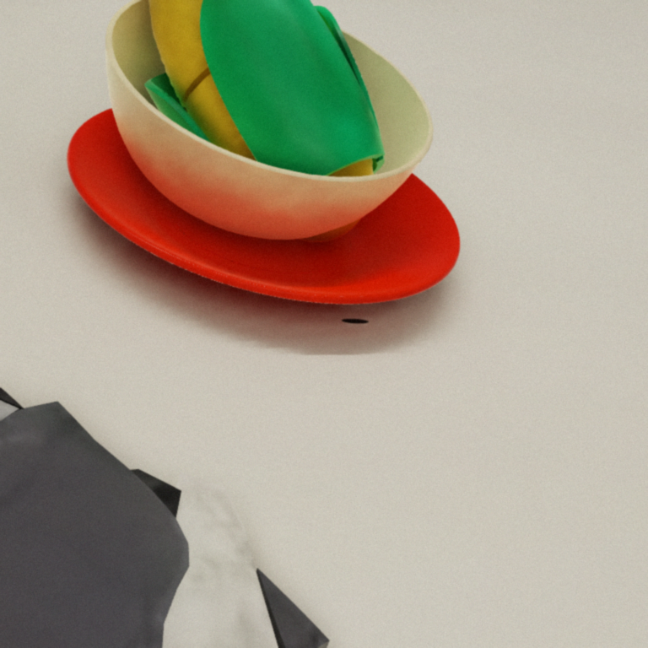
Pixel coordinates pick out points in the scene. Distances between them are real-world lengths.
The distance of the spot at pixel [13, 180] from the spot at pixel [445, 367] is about 11.0 cm.
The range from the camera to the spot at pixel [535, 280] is 28.6 cm.
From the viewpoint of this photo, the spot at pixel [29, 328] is 20.9 cm away.
